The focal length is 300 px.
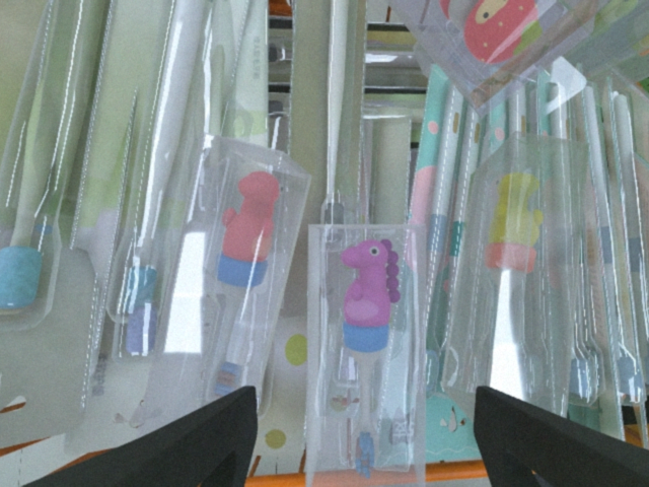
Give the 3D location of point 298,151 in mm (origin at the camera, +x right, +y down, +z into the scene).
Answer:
(-13, -52, 169)

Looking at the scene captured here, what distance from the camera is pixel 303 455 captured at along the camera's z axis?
0.196 metres

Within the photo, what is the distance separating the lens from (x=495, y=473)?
0.210ft

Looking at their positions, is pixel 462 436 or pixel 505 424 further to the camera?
pixel 462 436

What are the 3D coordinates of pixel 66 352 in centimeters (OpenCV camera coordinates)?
(-10.1, 4.3, 12.8)

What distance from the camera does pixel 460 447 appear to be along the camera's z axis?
0.172 metres

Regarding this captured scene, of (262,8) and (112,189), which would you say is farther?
(262,8)

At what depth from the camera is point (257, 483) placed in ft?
0.586

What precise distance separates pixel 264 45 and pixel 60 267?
0.482 feet

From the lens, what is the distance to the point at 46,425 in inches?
4.55

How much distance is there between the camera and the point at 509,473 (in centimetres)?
6.0

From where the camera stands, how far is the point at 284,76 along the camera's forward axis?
0.779 ft

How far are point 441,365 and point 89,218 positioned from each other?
0.188 metres

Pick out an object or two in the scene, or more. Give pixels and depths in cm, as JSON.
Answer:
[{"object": "cartoon toothbrush pack", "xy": [382, 280], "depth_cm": 12.3}]

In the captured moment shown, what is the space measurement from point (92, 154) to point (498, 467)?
0.185 metres

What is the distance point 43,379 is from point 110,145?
9.9 cm

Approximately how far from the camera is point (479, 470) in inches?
6.98

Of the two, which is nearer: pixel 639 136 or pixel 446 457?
pixel 446 457
